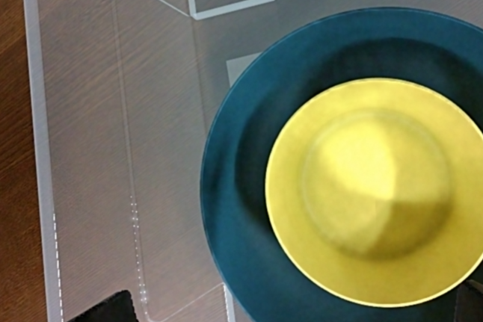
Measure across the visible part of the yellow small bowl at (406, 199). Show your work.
Actual span ≈ 12.0 cm
Opposite edges: (332, 293), (434, 91)
Apparent span = sqrt((434 - 332)^2 + (293 - 91)^2) = 226 px
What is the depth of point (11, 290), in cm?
30.5
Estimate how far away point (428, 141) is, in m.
0.215
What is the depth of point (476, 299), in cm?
7.9
